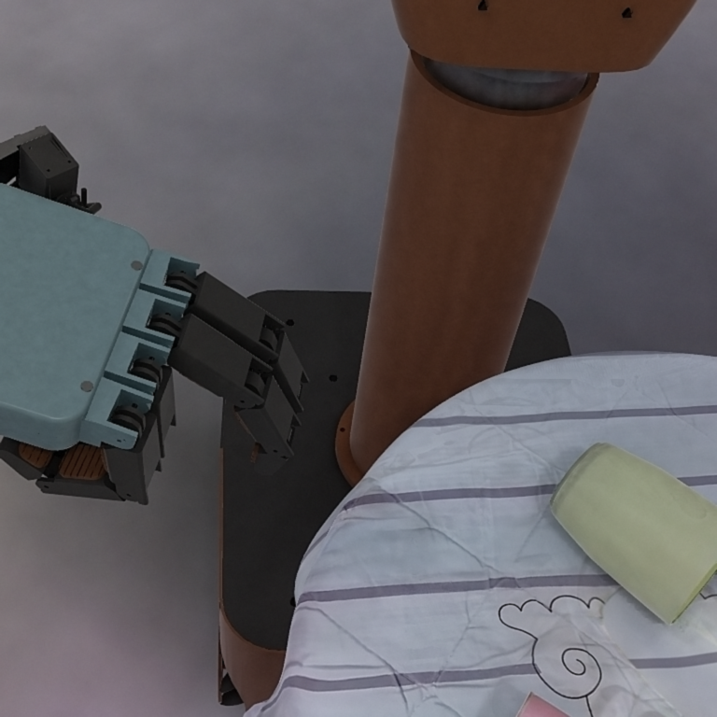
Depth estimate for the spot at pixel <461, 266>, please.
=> around 94.1 cm
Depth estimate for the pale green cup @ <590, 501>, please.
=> around 68.1 cm
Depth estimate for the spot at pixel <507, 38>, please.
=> around 73.4 cm
